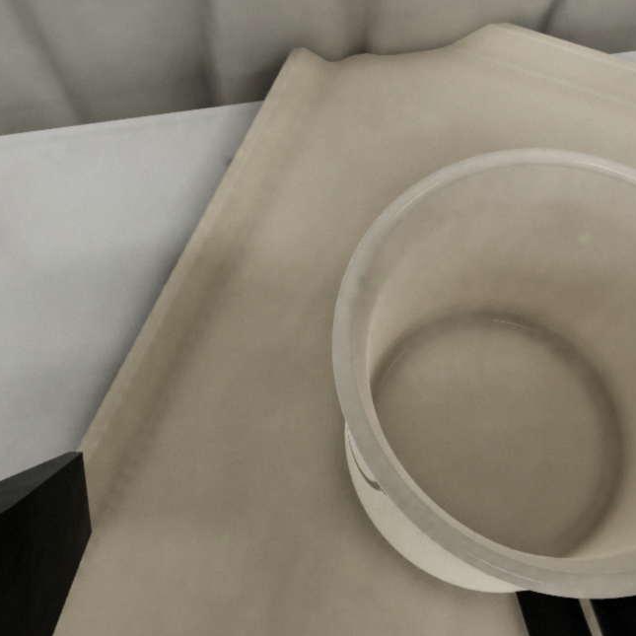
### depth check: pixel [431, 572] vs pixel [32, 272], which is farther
pixel [32, 272]

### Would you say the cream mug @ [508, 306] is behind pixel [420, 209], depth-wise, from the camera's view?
yes

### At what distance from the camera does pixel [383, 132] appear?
approx. 8.9 inches

